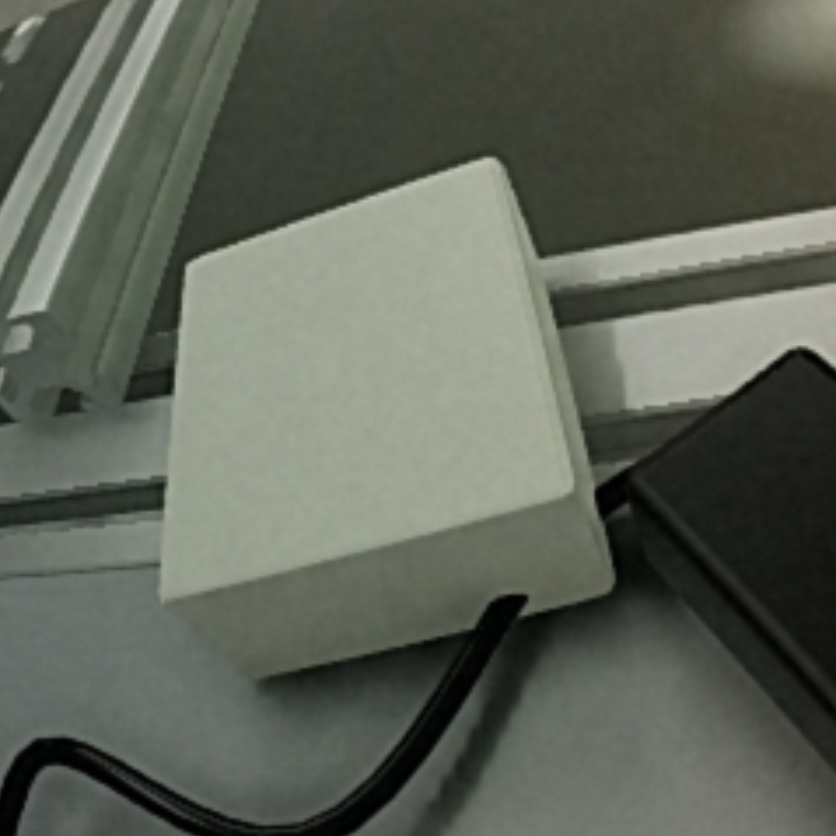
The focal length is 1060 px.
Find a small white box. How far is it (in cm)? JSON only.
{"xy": [369, 372], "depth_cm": 15.3}
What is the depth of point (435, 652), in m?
0.154
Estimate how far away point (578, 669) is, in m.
0.143
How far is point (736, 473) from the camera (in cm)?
12.7
